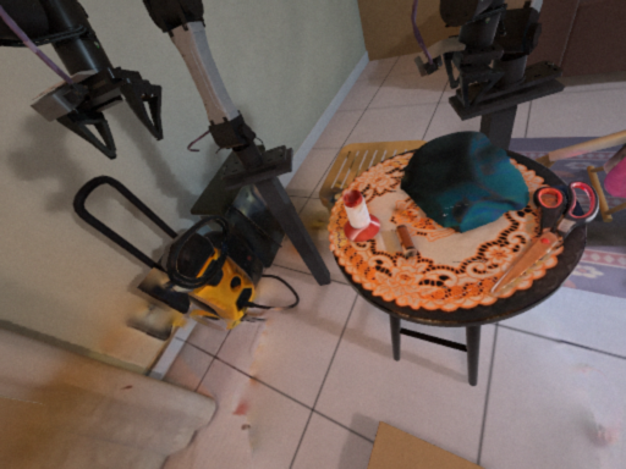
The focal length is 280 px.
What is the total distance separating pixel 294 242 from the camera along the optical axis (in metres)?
1.06

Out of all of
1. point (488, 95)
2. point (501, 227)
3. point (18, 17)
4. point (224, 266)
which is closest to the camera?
point (18, 17)

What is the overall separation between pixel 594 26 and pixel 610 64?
0.22 m

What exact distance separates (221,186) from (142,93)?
0.85 meters

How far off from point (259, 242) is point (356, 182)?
2.661 ft

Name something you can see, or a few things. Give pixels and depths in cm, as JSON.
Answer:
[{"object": "white thread spool", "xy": [357, 208], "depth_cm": 50.7}, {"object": "teal fabric", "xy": [473, 193], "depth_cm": 52.4}]

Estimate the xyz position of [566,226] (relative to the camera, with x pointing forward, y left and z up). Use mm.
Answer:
(426, -385, 12)

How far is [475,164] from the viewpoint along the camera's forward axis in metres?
0.57

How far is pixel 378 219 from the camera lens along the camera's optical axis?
573mm

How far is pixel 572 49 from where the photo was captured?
1.42 m

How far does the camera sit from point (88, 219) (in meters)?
0.85

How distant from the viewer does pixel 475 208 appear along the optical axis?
19.85 inches

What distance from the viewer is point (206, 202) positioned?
120.5cm

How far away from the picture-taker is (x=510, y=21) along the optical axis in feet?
1.76

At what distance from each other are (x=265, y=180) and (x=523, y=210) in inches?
24.61

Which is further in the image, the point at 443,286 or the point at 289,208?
the point at 289,208

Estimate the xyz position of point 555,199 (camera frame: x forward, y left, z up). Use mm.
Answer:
(472, -408, 59)

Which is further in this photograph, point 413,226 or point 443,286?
point 413,226
